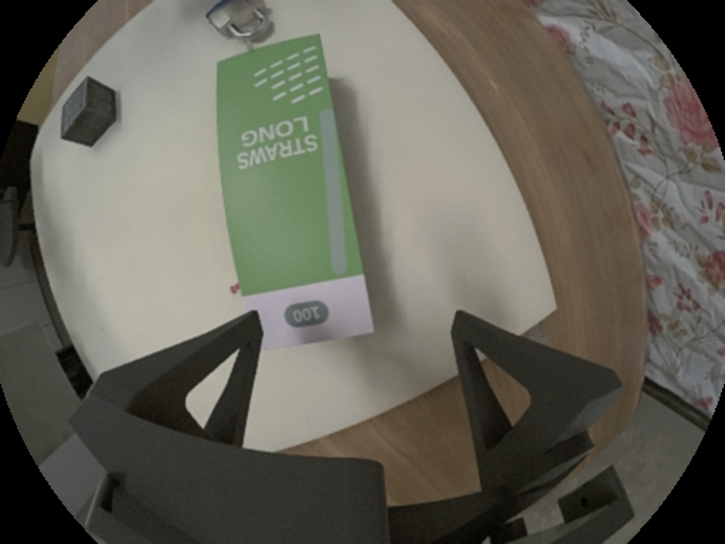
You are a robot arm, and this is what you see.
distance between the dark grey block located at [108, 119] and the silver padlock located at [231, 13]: 17.8 cm
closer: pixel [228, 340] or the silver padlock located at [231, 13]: Pixel [228, 340]
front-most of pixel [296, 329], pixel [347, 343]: Pixel [296, 329]
